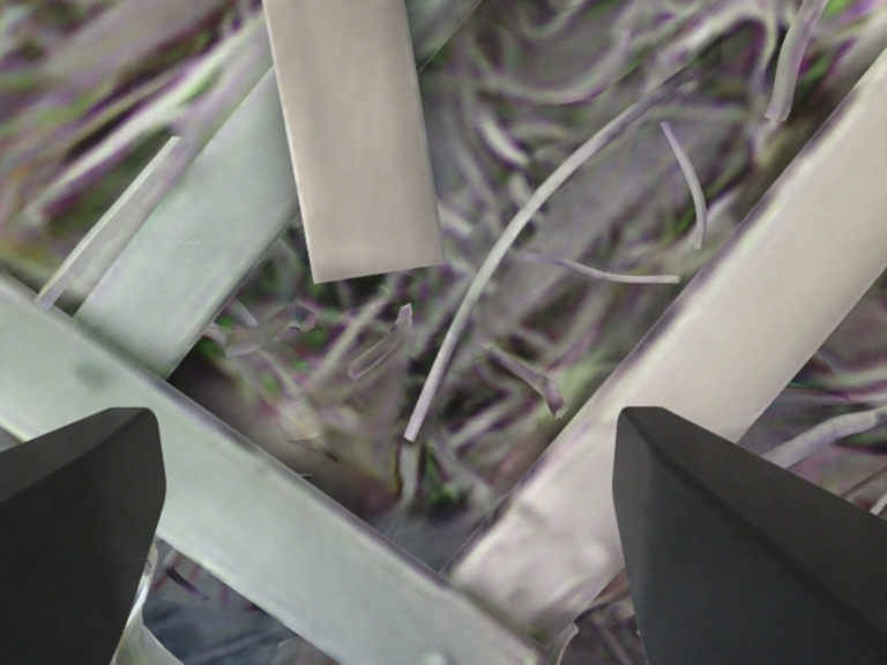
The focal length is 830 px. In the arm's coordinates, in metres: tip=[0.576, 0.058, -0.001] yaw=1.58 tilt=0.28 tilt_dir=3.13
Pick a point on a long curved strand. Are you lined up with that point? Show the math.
Long curved strand: at (490, 266)
Where the gripper would land: (416, 348)
Error right in the picture ≈ 0.016 m
Error up in the picture ≈ 0.018 m
Picture right, in the arm's axes = (cos(yaw), sin(yaw)) = (cos(1.58), sin(1.58)) = (-0.009, 1.000)
Picture up, in the arm's axes = (-sin(yaw), cos(yaw)) = (-1.000, -0.009)
Move = error right × picture right + error up × picture up = 0.016 × (-0.009, 1.000) + 0.018 × (-1.000, -0.009) = (-0.018, 0.016) m
Goal = tip + move = (0.576, 0.058) + (-0.018, 0.016) = (0.558, 0.074) m
Distance to move = √((-0.018)² + 0.016²) = 0.024 m
Lined up (within 0.02 m)? 0.024 ≥ 0.02, so no
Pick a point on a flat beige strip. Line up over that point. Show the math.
Flat beige strip: at (334, 65)
Where the gripper would land: (416, 348)
Error right in the picture ≈ -0.012 m
Error up in the picture ≈ 0.051 m
Picture right, in the arm's axes = (cos(yaw), sin(yaw)) = (cos(1.58), sin(1.58)) = (-0.009, 1.000)
Picture up, in the arm's axes = (-sin(yaw), cos(yaw)) = (-1.000, -0.009)
Move = error right × picture right + error up × picture up = -0.012 × (-0.009, 1.000) + 0.051 × (-1.000, -0.009) = (-0.051, -0.012) m
Goal = tip + move = (0.576, 0.058) + (-0.051, -0.012) = (0.525, 0.046) m
Distance to move = √((-0.051)² + (-0.012)²) = 0.052 m
Already lined up (within 0.02 m)? 0.052 ≥ 0.02, so no
